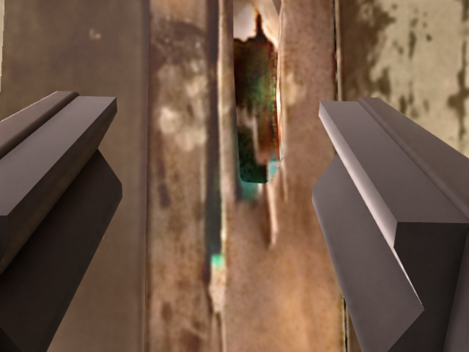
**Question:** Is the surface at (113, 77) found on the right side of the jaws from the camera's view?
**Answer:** no

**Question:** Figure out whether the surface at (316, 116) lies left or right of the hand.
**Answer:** right

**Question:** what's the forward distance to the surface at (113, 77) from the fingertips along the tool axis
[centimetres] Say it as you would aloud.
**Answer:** eleven centimetres

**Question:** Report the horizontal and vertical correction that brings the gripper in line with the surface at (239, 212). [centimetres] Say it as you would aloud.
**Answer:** right one centimetre / down five centimetres

